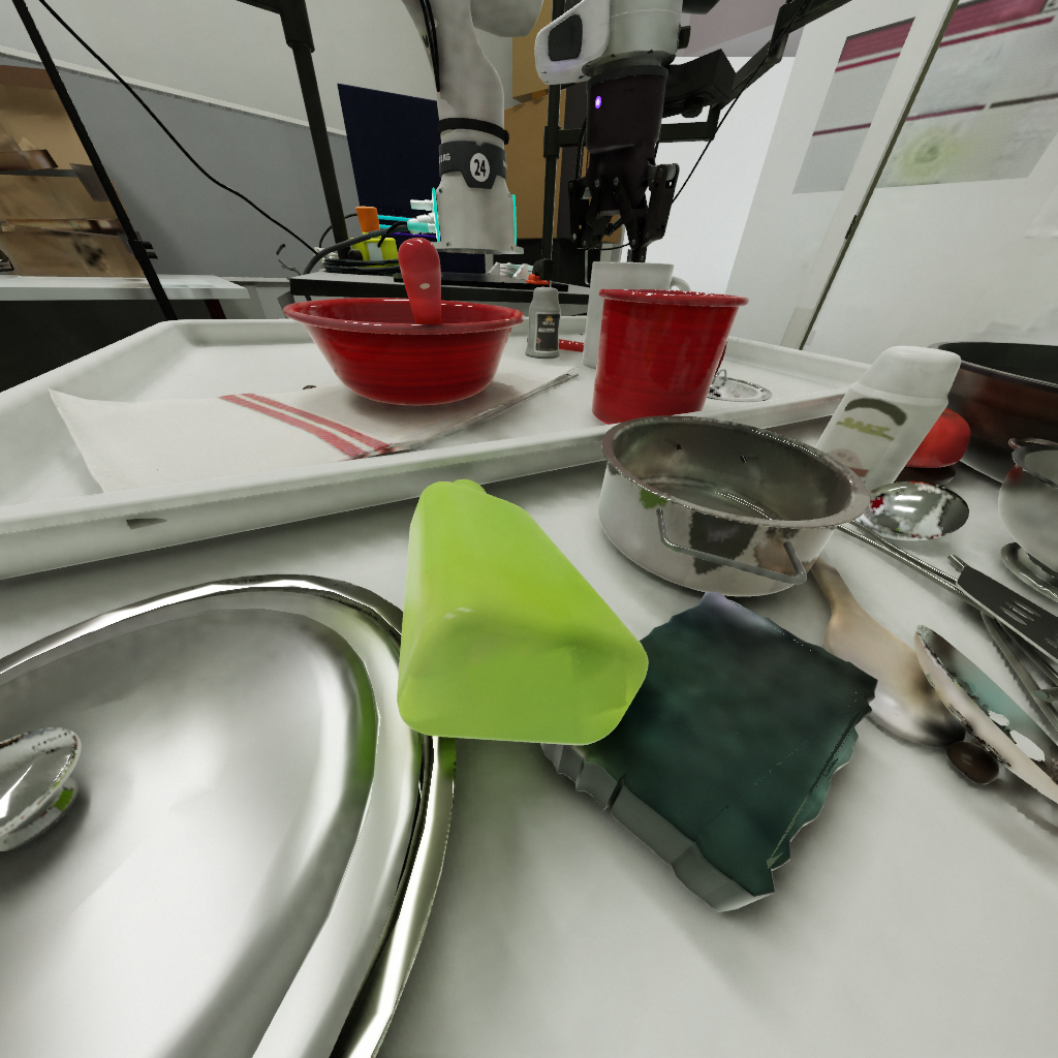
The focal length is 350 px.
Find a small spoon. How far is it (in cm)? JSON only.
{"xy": [983, 697], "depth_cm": 10.2}
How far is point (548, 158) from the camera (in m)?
0.87
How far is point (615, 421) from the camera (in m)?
0.25
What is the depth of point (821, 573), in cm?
13.8
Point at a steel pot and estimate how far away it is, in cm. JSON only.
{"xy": [771, 511], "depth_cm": 17.2}
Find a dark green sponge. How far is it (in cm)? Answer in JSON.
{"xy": [740, 690], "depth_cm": 8.2}
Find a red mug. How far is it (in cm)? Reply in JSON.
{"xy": [657, 356], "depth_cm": 21.5}
